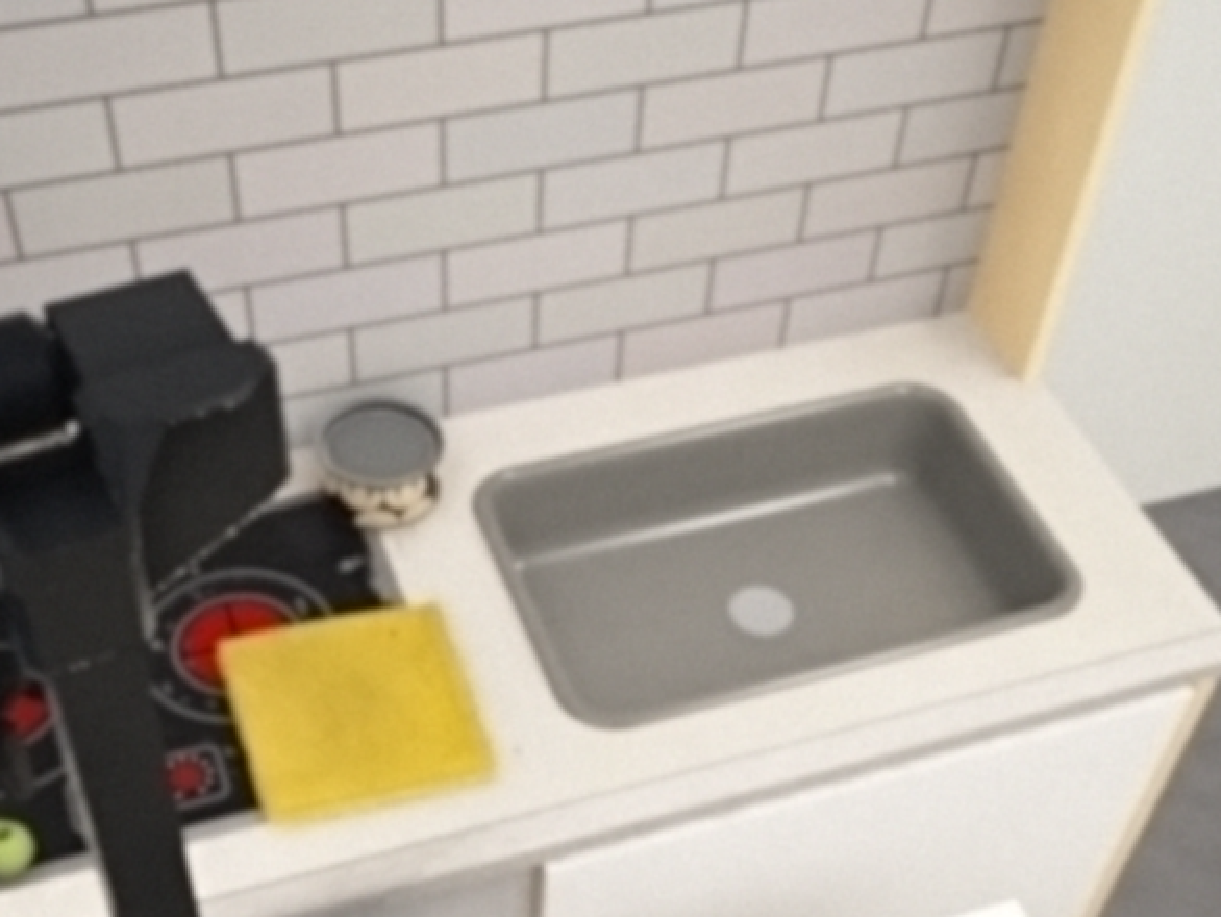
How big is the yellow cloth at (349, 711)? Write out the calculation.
Physical span ≈ 10.9 cm
Edges: (241, 736), (468, 684)
Span in the image = √((468 − 241)² + (736 − 684)²) = 233 px
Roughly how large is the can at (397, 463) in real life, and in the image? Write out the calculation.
Physical span ≈ 6.3 cm
Edges: (317, 463), (441, 463)
Span in the image = 441 − 317 = 124 px
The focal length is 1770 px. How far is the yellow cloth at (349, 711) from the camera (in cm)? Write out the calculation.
Depth = focal length × physical span ÷ span in the image = 1770 × 10.9 ÷ 233 = 82.8 cm
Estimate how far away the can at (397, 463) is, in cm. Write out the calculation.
Depth = focal length × physical span ÷ span in the image = 1770 × 6.3 ÷ 124 = 89.9 cm
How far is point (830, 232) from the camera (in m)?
0.97
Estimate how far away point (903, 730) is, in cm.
84.8
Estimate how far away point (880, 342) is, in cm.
103.3
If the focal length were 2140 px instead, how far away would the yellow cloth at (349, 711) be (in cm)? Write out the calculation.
Depth = focal length × physical span ÷ span in the image = 2140 × 10.9 ÷ 233 = 100.1 cm
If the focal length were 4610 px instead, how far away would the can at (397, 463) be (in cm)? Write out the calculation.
Depth = focal length × physical span ÷ span in the image = 4610 × 6.3 ÷ 124 = 234.2 cm
